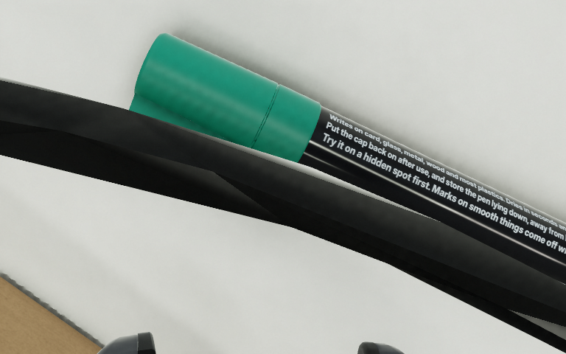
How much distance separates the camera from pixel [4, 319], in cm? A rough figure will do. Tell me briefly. In this image, the depth of pixel [4, 319] is roughly 15 cm.
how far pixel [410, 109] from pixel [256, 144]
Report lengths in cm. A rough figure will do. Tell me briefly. The distance from pixel [410, 109] to pixel [256, 144] is 4 cm.
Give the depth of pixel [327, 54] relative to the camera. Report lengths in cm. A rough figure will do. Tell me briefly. The z-distance from the camera to pixel [327, 54] is 13 cm.
